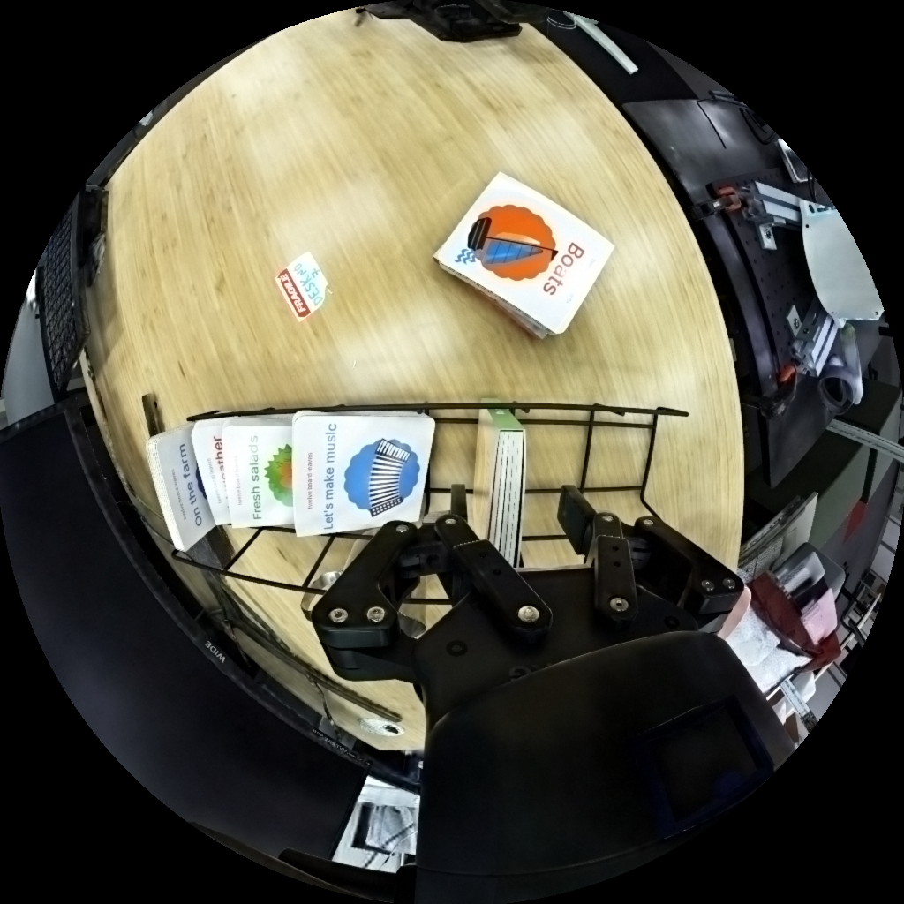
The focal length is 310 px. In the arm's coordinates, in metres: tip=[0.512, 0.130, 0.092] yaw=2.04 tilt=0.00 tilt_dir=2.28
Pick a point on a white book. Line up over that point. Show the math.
White book: pixel (342, 449)
Going straight down, the gripper lands at: (495, 452)
Gap right in the picture ≈ -0.105 m
Gap up in the picture ≈ 0.015 m
Picture right, in the arm's axes = (cos(yaw), sin(yaw)) = (cos(2.04), sin(2.04)) = (-0.452, 0.892)
Picture up, in the arm's axes = (-sin(yaw), cos(yaw)) = (-0.892, -0.452)
Move = gap right × picture right + gap up × picture up = -0.105 × (-0.452, 0.892) + 0.015 × (-0.892, -0.452) = (0.034, -0.100) m
Target = tip + move = (0.512, 0.130) + (0.034, -0.100) = (0.546, 0.030) m
Length of the move = √(0.034² + (-0.100)²) = 0.106 m
Lined up to begin with (within 0.02 m)? 0.106 ≥ 0.02, so no
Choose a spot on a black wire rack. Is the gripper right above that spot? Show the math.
Black wire rack: pixel (357, 408)
Going straight down, the gripper lands at: (495, 452)
Gap right in the picture ≈ -0.093 m
Gap up in the picture ≈ 0.043 m
Picture right, in the arm's axes = (cos(yaw), sin(yaw)) = (cos(2.04), sin(2.04)) = (-0.452, 0.892)
Picture up, in the arm's axes = (-sin(yaw), cos(yaw)) = (-0.892, -0.452)
Move = gap right × picture right + gap up × picture up = -0.093 × (-0.452, 0.892) + 0.043 × (-0.892, -0.452) = (0.004, -0.102) m
Target = tip + move = (0.512, 0.130) + (0.004, -0.102) = (0.516, 0.028) m
Length of the move = √(0.004² + (-0.102)²) = 0.102 m
Lined up (within 0.02 m)? 0.102 ≥ 0.02, so no
